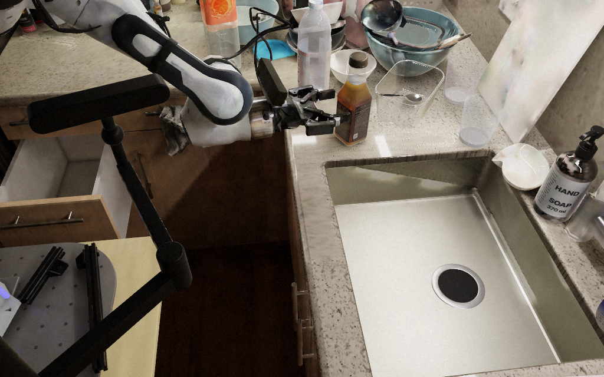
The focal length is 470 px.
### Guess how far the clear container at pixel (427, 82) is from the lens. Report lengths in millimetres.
1220 mm

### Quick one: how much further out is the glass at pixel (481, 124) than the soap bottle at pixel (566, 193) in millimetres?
155 mm

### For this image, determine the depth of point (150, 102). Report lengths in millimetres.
634 mm

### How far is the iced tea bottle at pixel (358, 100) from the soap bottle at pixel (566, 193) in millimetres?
442 mm

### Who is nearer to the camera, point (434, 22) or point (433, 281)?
point (433, 281)

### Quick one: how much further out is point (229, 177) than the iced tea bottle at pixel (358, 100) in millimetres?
562 mm

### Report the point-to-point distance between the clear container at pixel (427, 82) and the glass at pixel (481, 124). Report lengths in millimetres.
232 mm

